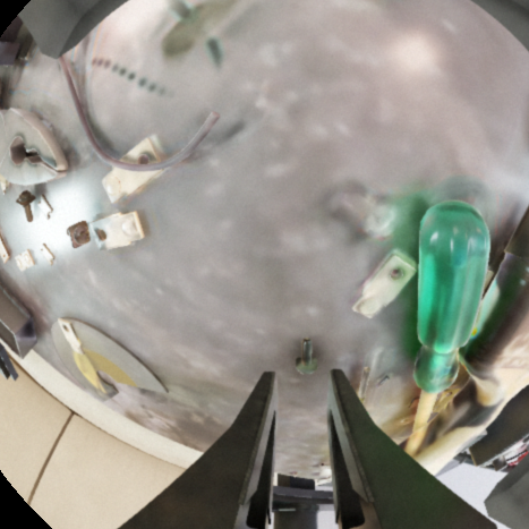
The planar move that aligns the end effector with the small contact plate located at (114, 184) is 6.5 centimeters left and 7.7 centimeters up.
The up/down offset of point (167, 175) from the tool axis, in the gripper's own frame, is 7.7 centimeters up.
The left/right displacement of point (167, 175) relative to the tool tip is 4.4 centimeters left.
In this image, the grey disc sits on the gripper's left.
